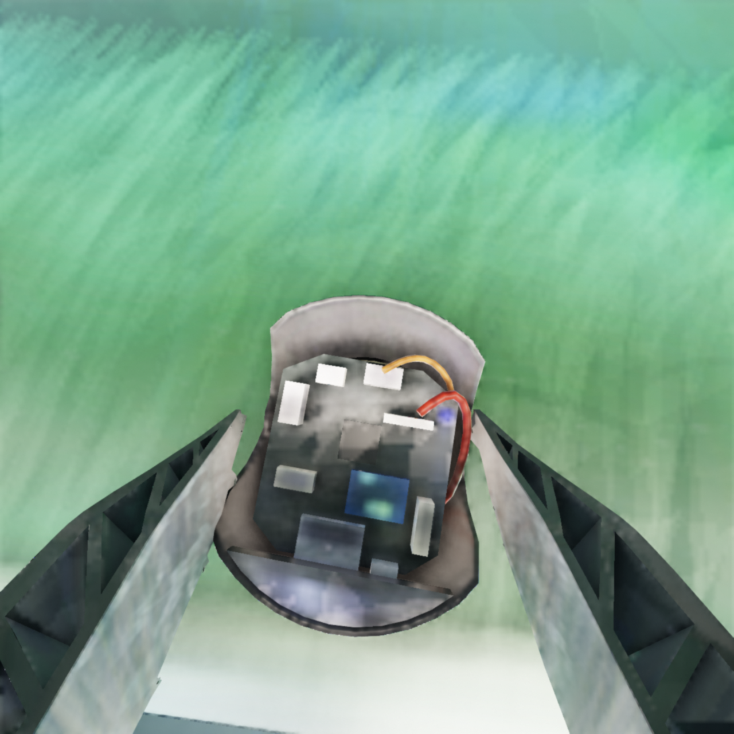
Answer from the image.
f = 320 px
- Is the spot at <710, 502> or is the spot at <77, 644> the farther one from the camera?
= spot at <710, 502>
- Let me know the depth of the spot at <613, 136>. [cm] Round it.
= 16
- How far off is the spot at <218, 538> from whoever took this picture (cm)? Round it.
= 8
